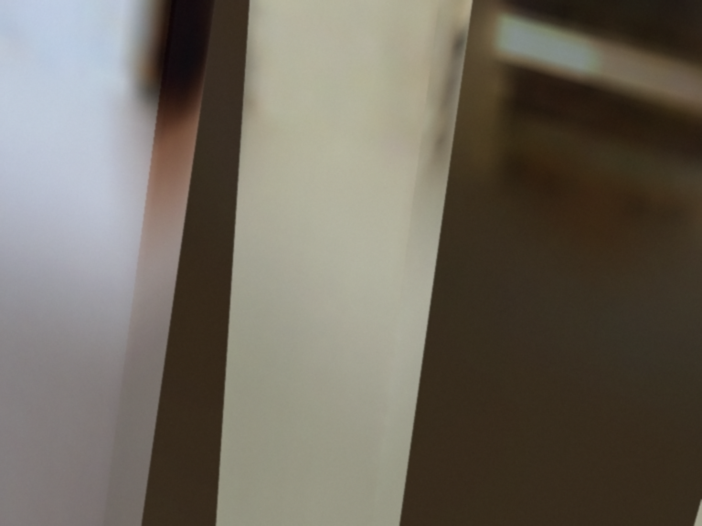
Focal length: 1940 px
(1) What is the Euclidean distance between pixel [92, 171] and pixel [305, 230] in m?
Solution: 0.046 m.
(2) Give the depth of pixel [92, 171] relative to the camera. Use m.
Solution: 0.408 m.
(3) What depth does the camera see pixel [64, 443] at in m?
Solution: 0.438 m.
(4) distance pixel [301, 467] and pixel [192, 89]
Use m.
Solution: 0.089 m.
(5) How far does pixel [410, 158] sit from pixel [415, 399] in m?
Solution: 0.065 m.
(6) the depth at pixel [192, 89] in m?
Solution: 0.404 m.
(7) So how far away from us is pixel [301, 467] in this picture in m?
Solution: 0.432 m.
